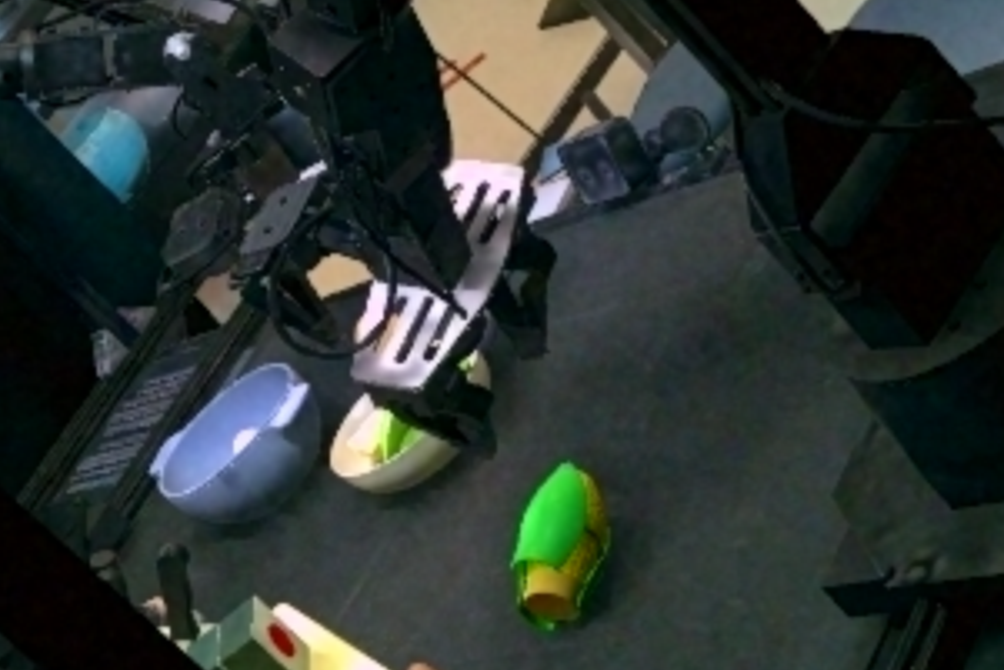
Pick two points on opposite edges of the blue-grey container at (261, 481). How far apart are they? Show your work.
True size ≈ 11.4 cm
Opposite edges: (182, 509), (312, 393)
Apparent size = √((312 - 182)² + (509 - 393)²) = 174 px
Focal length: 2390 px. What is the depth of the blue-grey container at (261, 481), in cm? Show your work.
Depth = focal length × true size / apparent size = 2390 × 11.4 / 174 = 156.6 cm
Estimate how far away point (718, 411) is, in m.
1.253
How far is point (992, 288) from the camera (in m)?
0.931
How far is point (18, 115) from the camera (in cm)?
208.9
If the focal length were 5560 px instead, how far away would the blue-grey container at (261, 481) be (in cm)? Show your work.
Depth = focal length × true size / apparent size = 5560 × 11.4 / 174 = 364.3 cm
